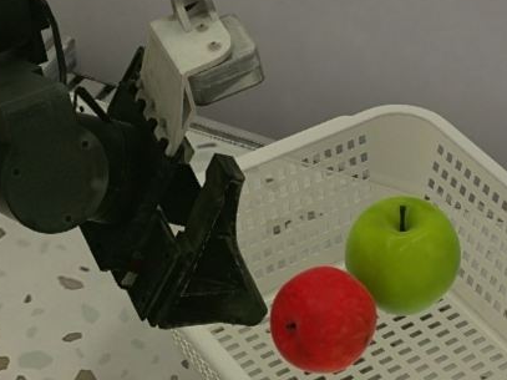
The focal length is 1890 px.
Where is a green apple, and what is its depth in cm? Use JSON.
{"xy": [402, 231], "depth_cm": 129.2}
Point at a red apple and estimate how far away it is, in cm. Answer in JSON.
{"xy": [331, 319], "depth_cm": 122.8}
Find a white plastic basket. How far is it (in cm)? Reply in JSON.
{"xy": [402, 168], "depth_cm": 135.2}
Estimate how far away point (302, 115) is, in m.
1.521
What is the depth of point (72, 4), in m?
1.577
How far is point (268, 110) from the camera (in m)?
1.536
